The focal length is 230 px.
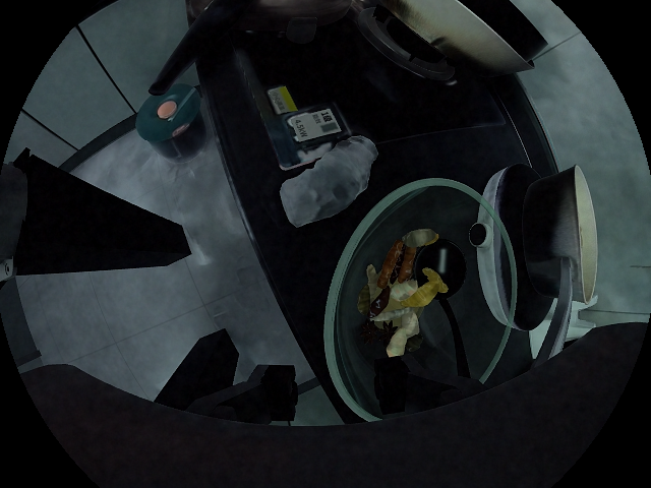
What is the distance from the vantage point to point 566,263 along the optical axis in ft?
0.478

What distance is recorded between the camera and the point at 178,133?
654 millimetres

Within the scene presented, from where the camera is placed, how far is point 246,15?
17.2 centimetres

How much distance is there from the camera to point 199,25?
0.506 feet

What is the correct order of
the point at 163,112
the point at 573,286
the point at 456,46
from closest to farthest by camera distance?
the point at 573,286 → the point at 456,46 → the point at 163,112

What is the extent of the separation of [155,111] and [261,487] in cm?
104.9

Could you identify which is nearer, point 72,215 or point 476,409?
point 476,409

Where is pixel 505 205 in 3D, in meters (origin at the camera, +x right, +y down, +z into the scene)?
(0.218, -0.046, 0.216)

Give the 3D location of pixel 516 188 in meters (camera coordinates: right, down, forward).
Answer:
(0.256, -0.074, 0.226)

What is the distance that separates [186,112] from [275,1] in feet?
2.275

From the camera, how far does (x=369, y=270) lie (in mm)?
208

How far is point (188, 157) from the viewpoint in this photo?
2.831ft

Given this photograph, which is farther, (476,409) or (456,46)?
(456,46)

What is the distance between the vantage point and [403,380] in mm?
65

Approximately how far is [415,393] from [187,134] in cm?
100.0

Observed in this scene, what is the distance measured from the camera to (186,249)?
33.16 inches

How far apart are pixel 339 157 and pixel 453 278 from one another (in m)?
0.169
